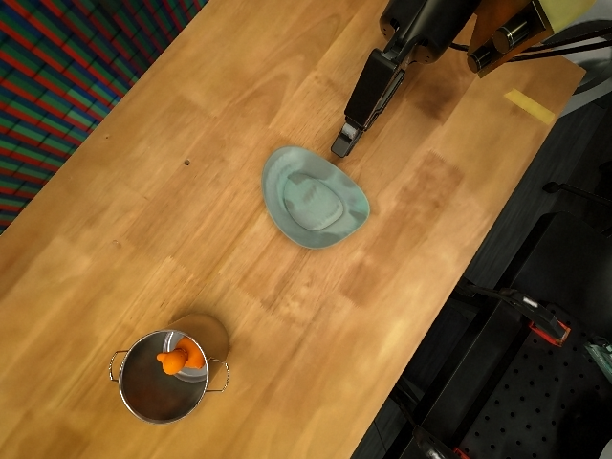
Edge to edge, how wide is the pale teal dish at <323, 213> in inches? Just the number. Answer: 6.4
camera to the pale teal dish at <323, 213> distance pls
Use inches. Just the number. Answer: 11.6
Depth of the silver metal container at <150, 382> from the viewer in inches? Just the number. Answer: 9.3
